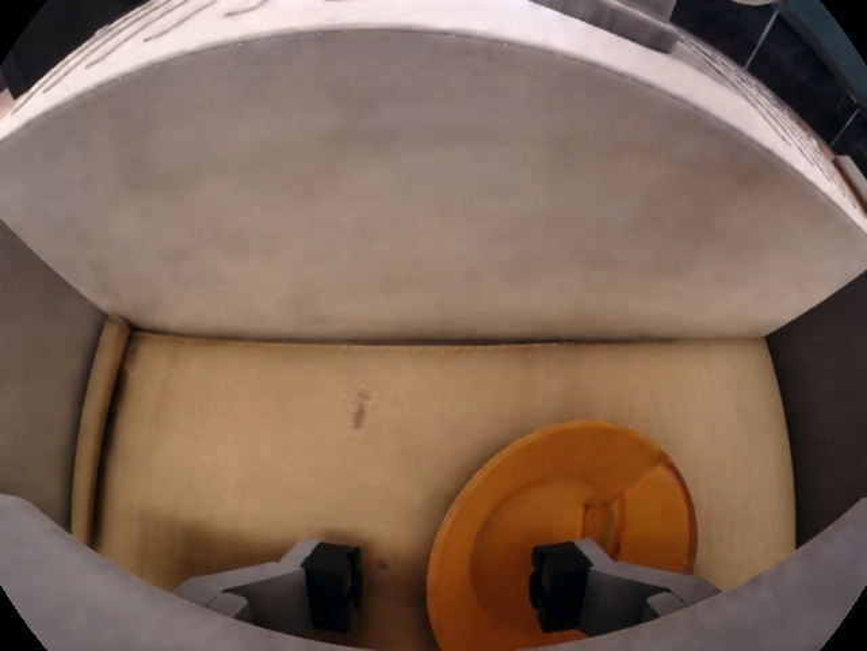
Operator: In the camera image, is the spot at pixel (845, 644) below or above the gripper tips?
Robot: below
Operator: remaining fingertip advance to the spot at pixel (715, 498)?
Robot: 3.0 cm
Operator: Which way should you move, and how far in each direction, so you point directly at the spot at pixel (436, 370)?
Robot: left: 0.3 cm, up: 5.3 cm
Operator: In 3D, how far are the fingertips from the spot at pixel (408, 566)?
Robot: 1.9 cm
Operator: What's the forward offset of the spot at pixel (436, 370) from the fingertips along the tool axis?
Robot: 3.5 cm
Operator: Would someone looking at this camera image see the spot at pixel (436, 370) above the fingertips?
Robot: yes
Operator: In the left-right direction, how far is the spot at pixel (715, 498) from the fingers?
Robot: right: 11.4 cm
